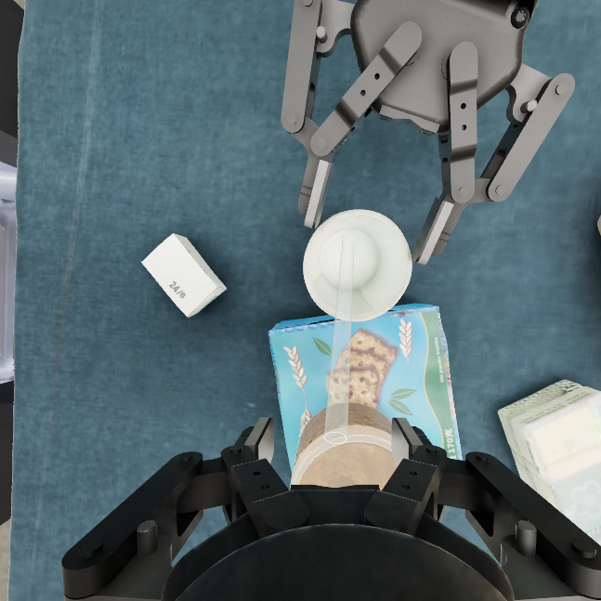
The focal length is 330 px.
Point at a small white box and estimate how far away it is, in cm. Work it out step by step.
Position in the image: (186, 273)
Edges: (159, 244), (207, 304)
Size in the image = √((207 - 159)² + (304 - 244)²) = 77 px
Physical size ≈ 6.1 cm
Depth = focal length × physical size / size in the image = 330 × 6.1 / 77 = 26.1 cm
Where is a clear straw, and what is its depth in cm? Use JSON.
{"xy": [342, 348], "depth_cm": 17.9}
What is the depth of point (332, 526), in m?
0.056
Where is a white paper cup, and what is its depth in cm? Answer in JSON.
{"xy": [383, 254], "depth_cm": 27.0}
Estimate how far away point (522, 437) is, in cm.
27.4
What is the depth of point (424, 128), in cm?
16.9
